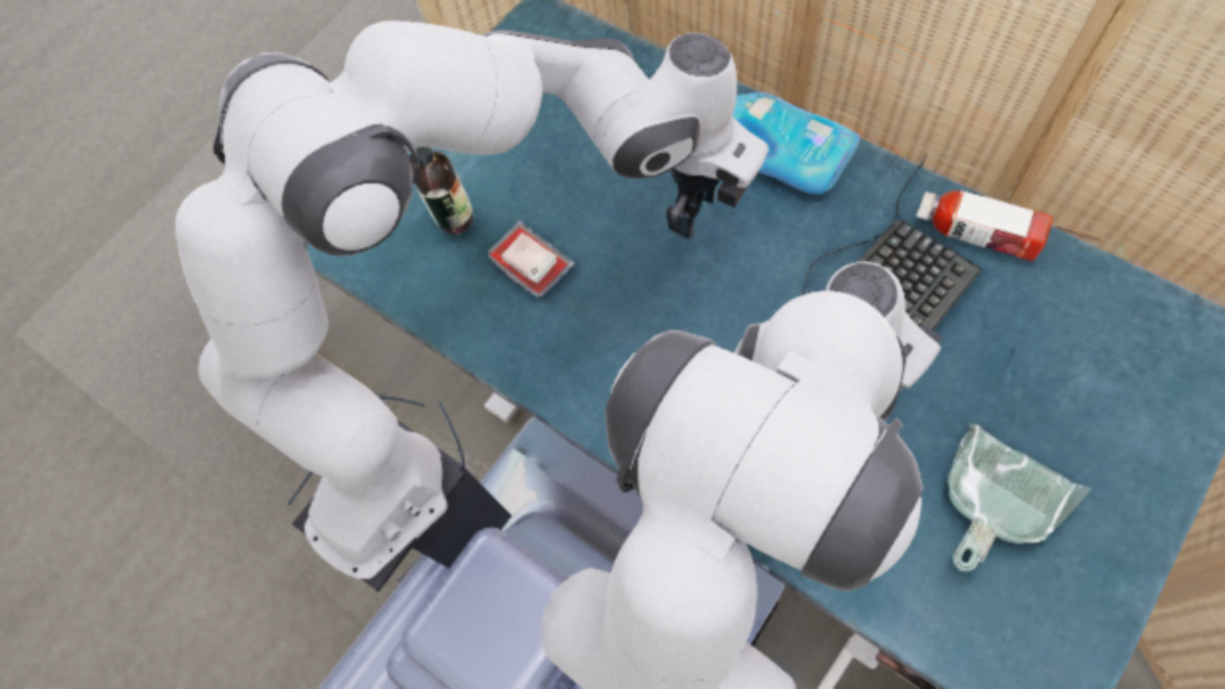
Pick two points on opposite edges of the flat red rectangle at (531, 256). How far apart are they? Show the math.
Actual size ≈ 8.6 cm
Endpoints: (513, 281), (544, 240)
Apparent size = √((544 − 513)² + (281 − 240)²) = 51 px
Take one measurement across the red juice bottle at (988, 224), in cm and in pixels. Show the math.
Actual size ≈ 7.4 cm
Endpoints: (982, 246), (996, 199)
Apparent size = √((996 − 982)² + (246 − 199)²) = 49 px
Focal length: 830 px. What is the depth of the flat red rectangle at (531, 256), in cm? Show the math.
Depth = focal length × actual size / apparent size = 830 × 8.6 / 51 = 140.0 cm
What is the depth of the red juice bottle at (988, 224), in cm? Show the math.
Depth = focal length × actual size / apparent size = 830 × 7.4 / 49 = 125.3 cm
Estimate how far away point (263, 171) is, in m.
0.69
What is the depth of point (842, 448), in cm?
51.0
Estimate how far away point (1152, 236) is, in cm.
157.0
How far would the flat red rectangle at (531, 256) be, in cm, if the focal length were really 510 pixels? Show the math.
Depth = focal length × actual size / apparent size = 510 × 8.6 / 51 = 86.0 cm
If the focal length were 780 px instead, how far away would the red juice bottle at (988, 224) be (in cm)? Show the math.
Depth = focal length × actual size / apparent size = 780 × 7.4 / 49 = 117.8 cm
